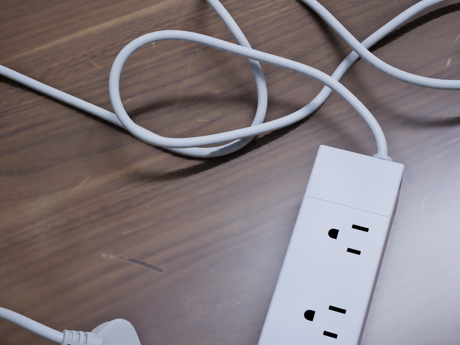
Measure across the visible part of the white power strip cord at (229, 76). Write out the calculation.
Physical span ≈ 8.2 cm
Edges: (229, 14), (230, 153)
Span in the image = √((230 - 229)² + (153 - 14)²) = 139 px
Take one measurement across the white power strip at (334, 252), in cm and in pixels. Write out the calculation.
Physical span ≈ 4.7 cm
Edges: (289, 241), (381, 265)
Span in the image = √((381 - 289)² + (265 - 241)²) = 95 px
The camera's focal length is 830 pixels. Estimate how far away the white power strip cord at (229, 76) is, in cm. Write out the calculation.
Distance = focal length · physical span / span in the image = 830 · 8.2 / 139 = 49.0 cm
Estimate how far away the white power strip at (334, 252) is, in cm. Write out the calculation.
Distance = focal length · physical span / span in the image = 830 · 4.7 / 95 = 41.1 cm
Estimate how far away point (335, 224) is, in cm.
41.9
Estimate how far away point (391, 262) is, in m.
0.460
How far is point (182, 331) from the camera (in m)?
0.458
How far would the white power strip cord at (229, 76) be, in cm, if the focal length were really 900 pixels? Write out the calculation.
Distance = focal length · physical span / span in the image = 900 · 8.2 / 139 = 53.1 cm
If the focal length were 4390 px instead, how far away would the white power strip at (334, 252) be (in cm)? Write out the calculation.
Distance = focal length · physical span / span in the image = 4390 · 4.7 / 95 = 217.2 cm
